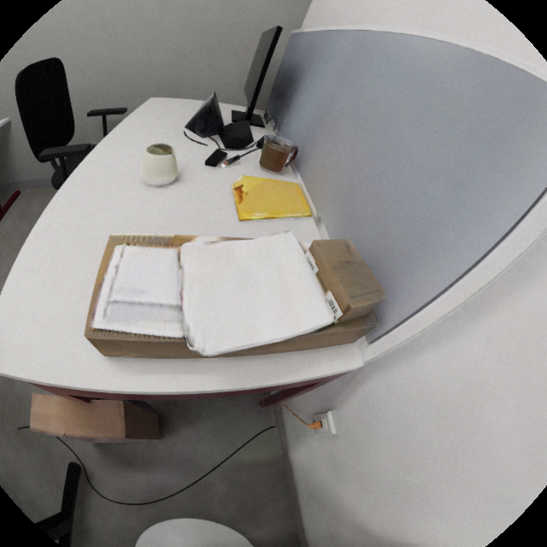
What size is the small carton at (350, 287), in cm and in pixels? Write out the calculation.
Real size ≈ 13.4 cm
Endpoints: (330, 239), (362, 315)
Size in pixels = √((362 − 330)² + (315 − 239)²) = 82 px
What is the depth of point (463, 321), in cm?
27.9
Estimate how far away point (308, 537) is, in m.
0.547
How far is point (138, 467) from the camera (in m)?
0.641
